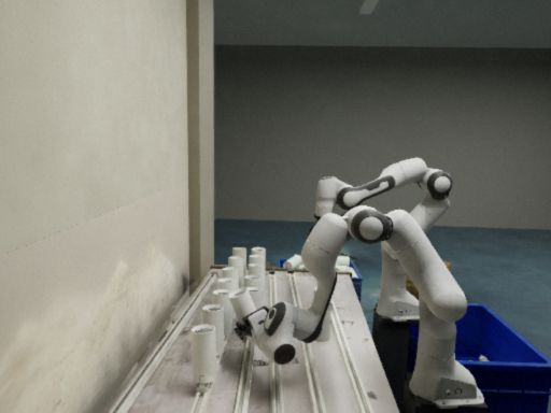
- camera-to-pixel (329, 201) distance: 1.85m.
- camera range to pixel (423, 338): 1.31m.
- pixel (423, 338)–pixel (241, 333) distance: 0.60m.
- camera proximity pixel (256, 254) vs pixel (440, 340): Pixel (440, 340).
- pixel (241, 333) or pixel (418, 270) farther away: Pixel (241, 333).
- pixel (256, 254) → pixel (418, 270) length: 1.12m.
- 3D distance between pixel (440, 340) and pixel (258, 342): 0.56m.
